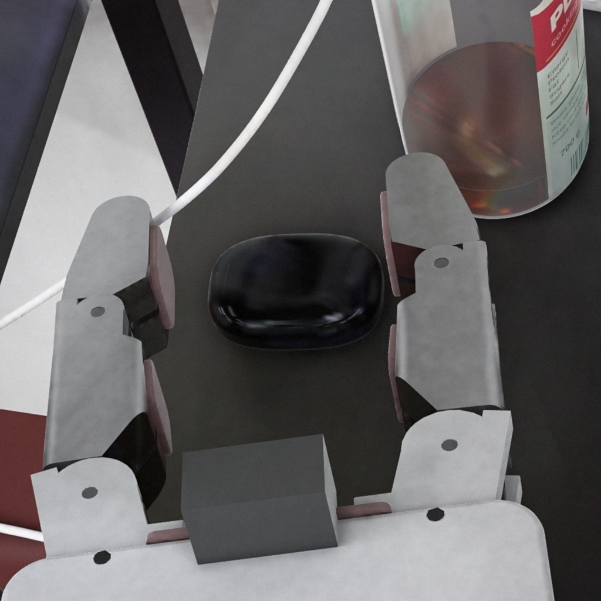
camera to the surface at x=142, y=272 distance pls About 67.9 centimetres from the camera.
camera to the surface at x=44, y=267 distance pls About 143.3 centimetres from the camera.
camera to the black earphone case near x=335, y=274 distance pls About 72.8 centimetres from the camera.
